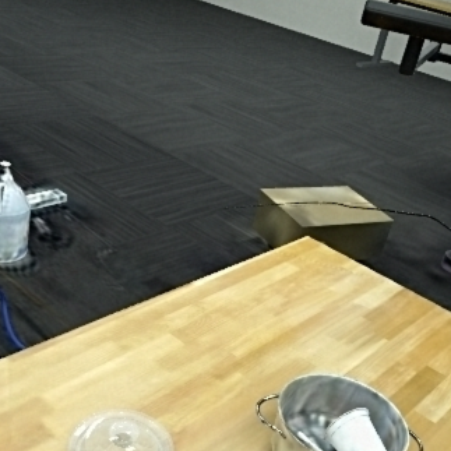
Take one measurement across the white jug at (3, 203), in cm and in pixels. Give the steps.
Real size ≈ 33.5 cm
Endpoints: (3, 161), (3, 262)
Size in pixels = 262 − 161 = 101 px
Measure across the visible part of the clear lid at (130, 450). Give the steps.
Real size ≈ 9.2 cm
Endpoints: (67, 450), (174, 450)
Size in pixels = 174 − 67 = 107 px
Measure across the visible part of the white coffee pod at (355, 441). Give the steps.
Real size ≈ 4.1 cm
Endpoints: (336, 450), (376, 432)
Size in pixels = √((376 − 336)² + (450 − 432)²) = 44 px
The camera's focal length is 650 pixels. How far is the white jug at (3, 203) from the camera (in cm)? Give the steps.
Depth = focal length × real size / size in pixels = 650 × 33.5 / 101 = 215.6 cm
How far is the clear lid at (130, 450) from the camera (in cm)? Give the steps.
Depth = focal length × real size / size in pixels = 650 × 9.2 / 107 = 55.9 cm
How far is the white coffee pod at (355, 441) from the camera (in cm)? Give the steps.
Depth = focal length × real size / size in pixels = 650 × 4.1 / 44 = 60.6 cm
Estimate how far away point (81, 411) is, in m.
0.61
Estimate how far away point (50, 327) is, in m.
1.91
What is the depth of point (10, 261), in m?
2.17
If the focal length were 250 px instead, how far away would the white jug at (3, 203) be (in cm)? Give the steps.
Depth = focal length × real size / size in pixels = 250 × 33.5 / 101 = 82.9 cm
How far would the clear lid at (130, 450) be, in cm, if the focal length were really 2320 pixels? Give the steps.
Depth = focal length × real size / size in pixels = 2320 × 9.2 / 107 = 199.5 cm
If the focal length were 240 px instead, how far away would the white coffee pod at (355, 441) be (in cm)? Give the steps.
Depth = focal length × real size / size in pixels = 240 × 4.1 / 44 = 22.4 cm
